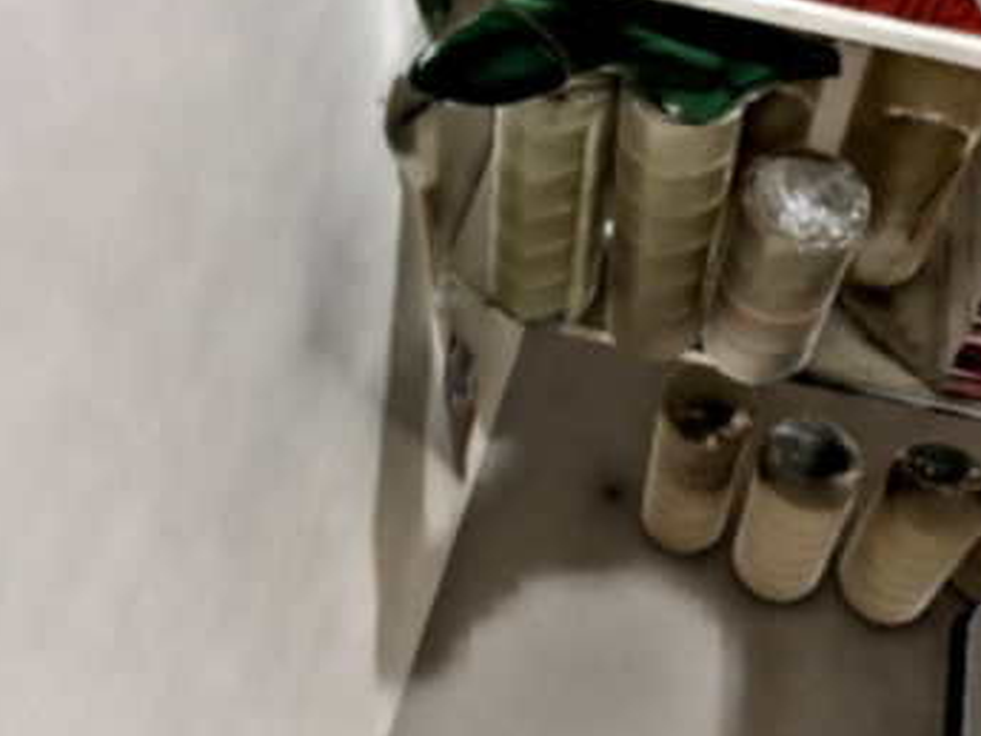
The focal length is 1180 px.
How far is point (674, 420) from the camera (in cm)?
123.6
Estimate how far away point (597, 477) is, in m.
1.490
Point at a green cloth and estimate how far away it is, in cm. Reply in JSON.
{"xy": [577, 24], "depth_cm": 81.6}
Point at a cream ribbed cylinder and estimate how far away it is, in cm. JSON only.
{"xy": [802, 452], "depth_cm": 123.7}
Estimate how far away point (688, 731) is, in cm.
131.6
